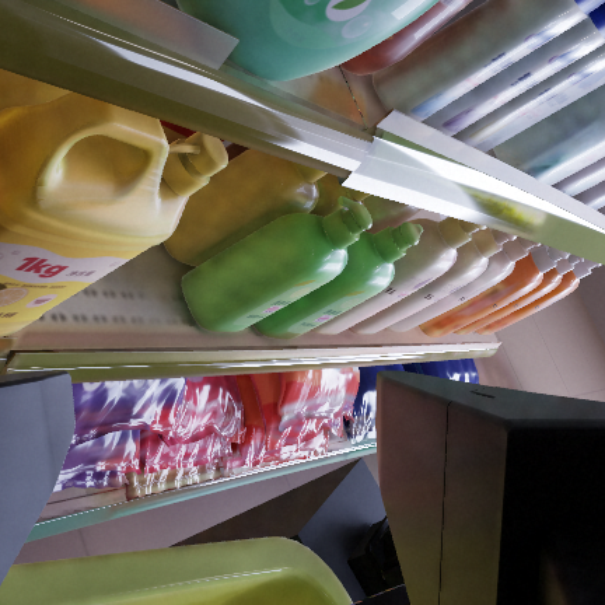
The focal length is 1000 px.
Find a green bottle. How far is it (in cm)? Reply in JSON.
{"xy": [248, 275], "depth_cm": 92.0}
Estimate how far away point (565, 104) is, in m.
0.814
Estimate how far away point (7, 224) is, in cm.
55.1
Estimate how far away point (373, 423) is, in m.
1.988
